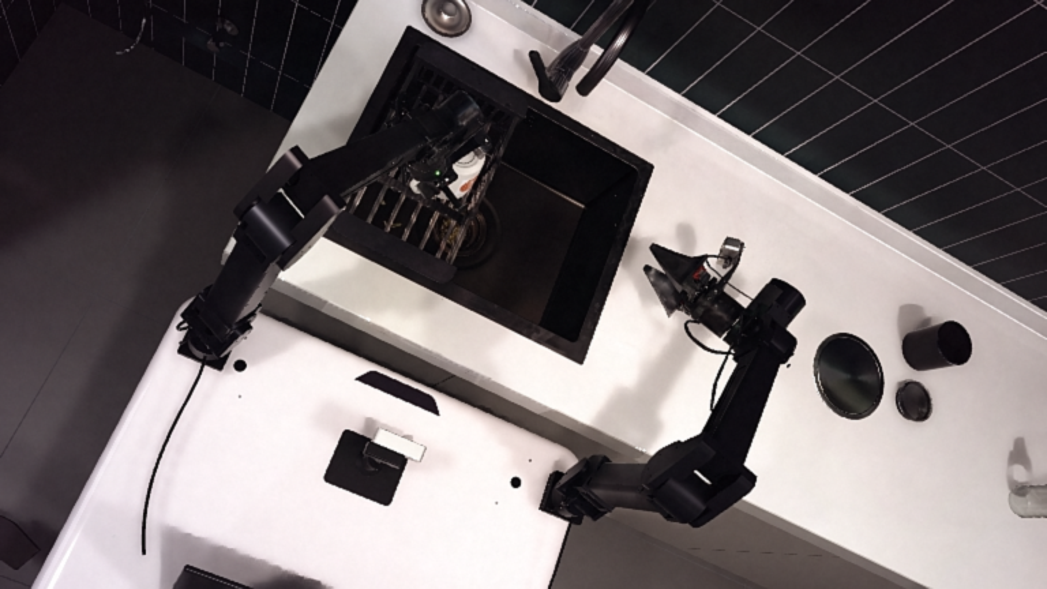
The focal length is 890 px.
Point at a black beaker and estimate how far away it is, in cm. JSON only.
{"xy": [952, 344], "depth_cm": 171.5}
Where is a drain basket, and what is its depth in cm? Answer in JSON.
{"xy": [457, 74], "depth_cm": 151.1}
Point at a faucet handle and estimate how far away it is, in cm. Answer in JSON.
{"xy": [552, 92], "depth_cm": 147.9}
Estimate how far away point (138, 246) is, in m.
2.060
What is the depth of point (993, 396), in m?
1.792
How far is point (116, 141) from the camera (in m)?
2.096
